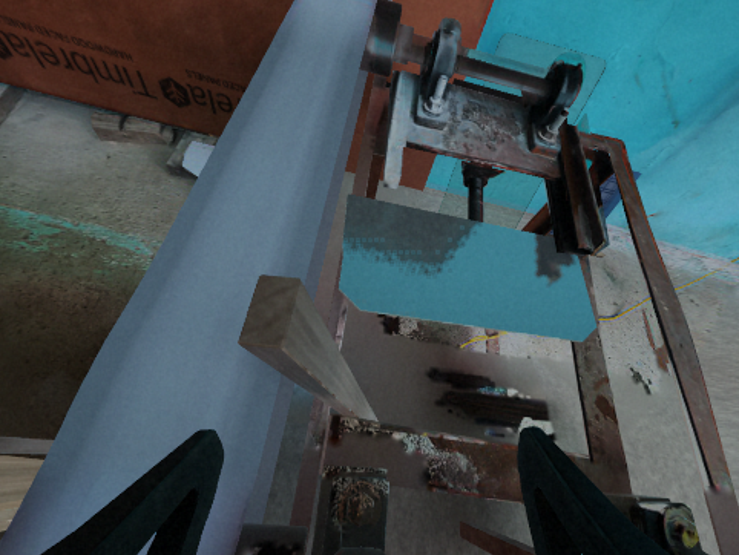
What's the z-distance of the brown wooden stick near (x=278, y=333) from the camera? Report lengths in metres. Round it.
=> 0.14 metres.
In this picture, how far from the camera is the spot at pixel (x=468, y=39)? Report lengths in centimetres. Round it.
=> 95 centimetres.
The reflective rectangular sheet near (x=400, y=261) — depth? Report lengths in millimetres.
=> 428 millimetres.
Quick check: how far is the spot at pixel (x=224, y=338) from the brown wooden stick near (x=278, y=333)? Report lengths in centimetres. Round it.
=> 10 centimetres.
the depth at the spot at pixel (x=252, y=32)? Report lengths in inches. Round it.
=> 41 inches.
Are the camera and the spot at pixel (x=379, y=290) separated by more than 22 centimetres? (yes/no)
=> Yes.
